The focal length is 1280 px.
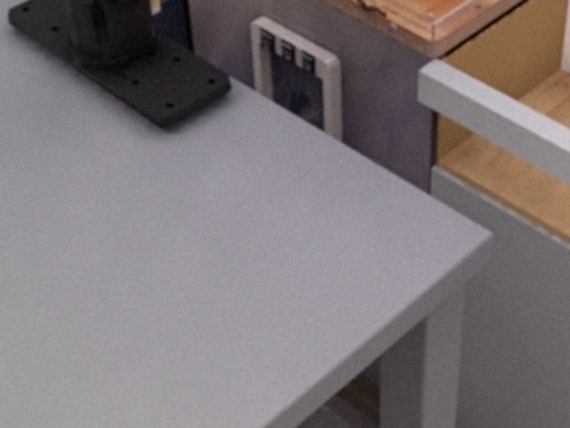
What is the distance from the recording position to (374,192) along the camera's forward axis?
0.900 metres

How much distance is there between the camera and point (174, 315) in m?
0.826

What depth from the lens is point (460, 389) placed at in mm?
1270

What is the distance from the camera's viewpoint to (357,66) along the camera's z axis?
111.9 centimetres

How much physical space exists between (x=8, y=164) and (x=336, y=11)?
319 mm

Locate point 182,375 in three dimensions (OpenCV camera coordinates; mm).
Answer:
(-61, 97, 790)

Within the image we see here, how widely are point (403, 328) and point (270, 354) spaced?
0.092m

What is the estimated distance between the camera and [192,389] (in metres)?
0.782

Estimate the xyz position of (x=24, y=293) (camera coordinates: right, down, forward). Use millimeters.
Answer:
(-165, 50, 847)

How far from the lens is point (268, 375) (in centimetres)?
78.6

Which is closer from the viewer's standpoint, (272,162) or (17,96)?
(272,162)

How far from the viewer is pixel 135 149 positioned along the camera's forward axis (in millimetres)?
946

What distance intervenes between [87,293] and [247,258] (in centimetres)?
10.5

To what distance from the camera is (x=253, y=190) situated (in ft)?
2.978

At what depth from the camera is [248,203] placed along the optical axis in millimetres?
898

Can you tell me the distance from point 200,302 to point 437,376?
21.5cm

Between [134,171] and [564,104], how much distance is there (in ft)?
1.428

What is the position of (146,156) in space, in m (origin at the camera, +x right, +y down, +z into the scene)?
(-0.099, -0.041, 0.939)

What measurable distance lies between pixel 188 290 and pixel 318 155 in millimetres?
154
